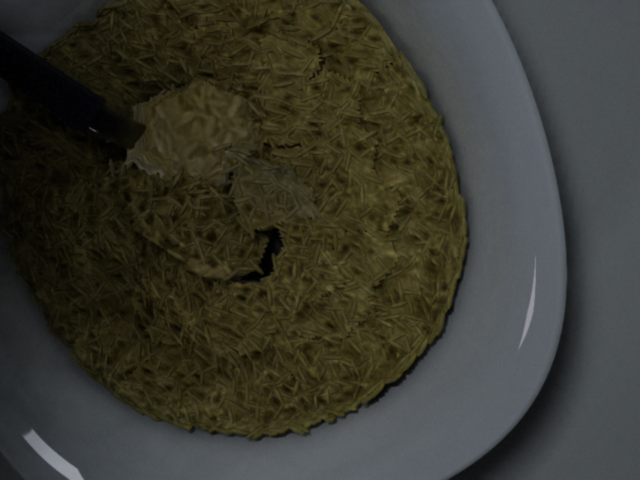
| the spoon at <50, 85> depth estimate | 552 mm |
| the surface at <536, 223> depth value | 509 mm |
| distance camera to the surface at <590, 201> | 542 mm |
